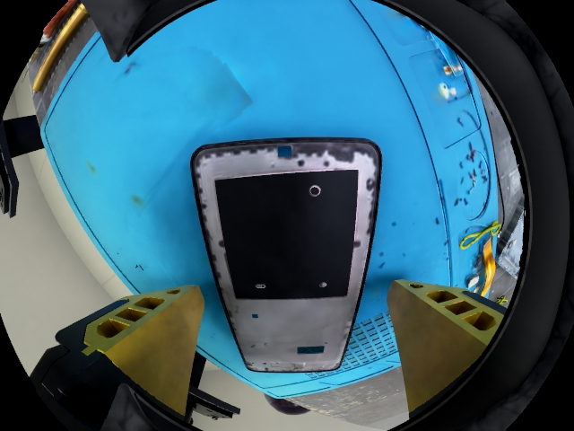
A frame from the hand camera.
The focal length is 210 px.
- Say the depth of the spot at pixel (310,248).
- 3.5 in
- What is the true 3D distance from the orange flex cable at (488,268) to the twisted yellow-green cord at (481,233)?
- 1.3 in
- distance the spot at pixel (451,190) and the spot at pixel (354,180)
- 2.2 in
